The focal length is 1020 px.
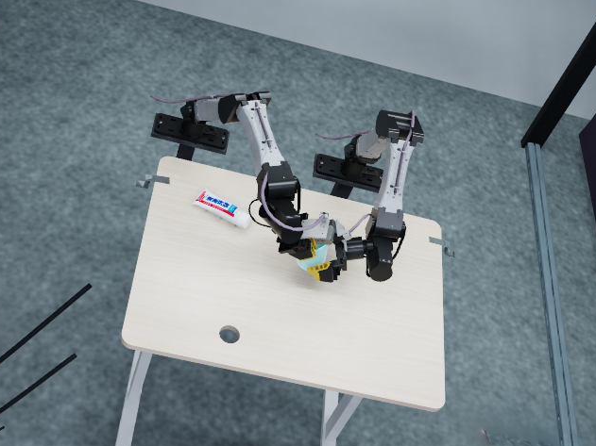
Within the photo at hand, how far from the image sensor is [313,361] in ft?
8.12

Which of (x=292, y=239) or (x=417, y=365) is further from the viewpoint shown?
(x=417, y=365)

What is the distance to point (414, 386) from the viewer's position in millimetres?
2510

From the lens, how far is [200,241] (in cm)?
260.6

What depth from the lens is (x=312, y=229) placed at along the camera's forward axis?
239.6 centimetres

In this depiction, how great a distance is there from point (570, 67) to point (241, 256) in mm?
1967

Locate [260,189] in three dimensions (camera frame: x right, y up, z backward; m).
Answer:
(-0.086, 0.076, -2.340)

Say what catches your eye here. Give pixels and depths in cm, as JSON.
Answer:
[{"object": "white toothpaste tube", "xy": [222, 206], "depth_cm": 265.4}]

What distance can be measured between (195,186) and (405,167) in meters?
0.58

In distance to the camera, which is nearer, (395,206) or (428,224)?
(395,206)

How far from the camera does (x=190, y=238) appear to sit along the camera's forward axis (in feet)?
8.54

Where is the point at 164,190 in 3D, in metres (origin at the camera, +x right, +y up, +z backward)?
(-0.348, 0.084, -2.676)

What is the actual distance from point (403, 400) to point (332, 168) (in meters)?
0.72

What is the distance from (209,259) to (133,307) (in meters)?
0.25

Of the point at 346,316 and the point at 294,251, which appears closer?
the point at 294,251

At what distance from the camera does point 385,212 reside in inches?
97.73

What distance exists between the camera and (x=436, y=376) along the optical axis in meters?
2.55

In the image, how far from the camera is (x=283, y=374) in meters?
2.43
